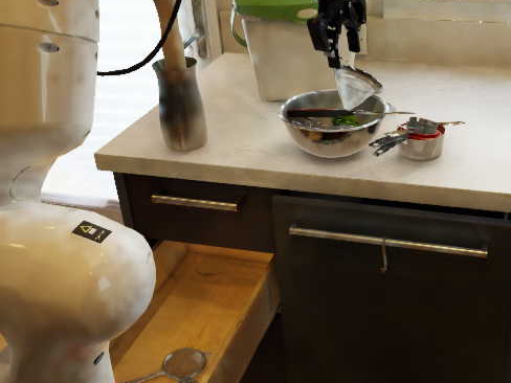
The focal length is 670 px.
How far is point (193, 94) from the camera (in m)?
1.20
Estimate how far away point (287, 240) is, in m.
1.19
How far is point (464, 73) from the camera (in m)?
1.57
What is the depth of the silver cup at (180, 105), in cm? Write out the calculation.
True size ≈ 15.4 cm
Edges: (176, 70), (187, 151)
Apparent size = √((187 − 176)² + (151 − 70)²) = 82 px
Depth = focal length × true size ÷ apparent size = 670 × 15.4 ÷ 82 = 125.8 cm
